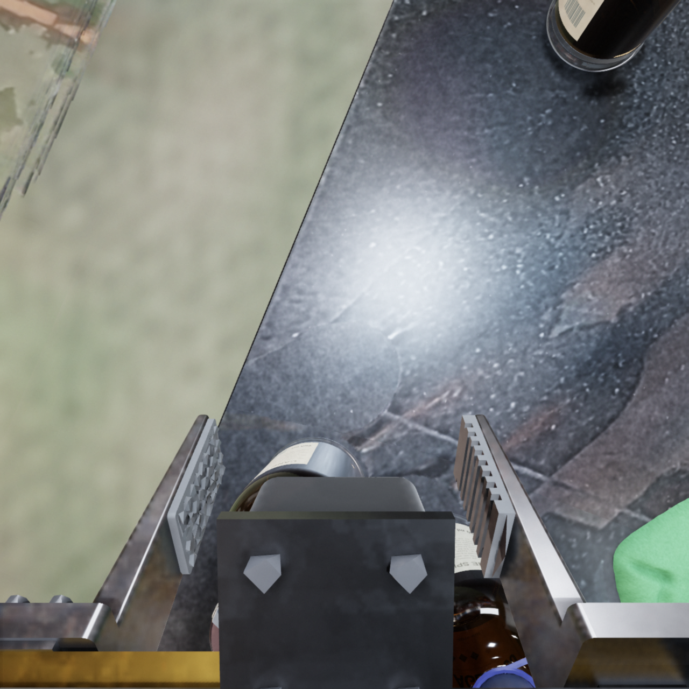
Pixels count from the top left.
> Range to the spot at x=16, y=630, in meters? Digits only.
0.077
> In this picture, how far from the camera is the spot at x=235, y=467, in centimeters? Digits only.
43.0
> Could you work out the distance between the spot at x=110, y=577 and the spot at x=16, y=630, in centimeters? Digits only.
1.8
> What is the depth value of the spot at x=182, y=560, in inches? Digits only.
4.5
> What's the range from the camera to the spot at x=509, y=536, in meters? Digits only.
0.108
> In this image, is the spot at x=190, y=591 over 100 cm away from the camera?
No.
